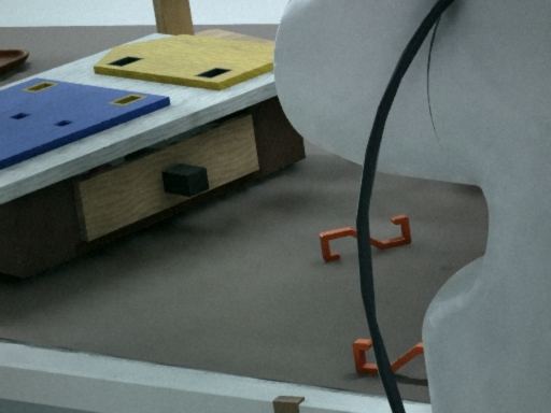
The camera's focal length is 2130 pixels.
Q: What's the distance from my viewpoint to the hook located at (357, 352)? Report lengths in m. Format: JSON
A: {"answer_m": 1.30}
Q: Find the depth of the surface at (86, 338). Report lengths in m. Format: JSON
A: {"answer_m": 1.43}
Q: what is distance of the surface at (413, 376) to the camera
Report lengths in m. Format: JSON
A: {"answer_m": 1.29}
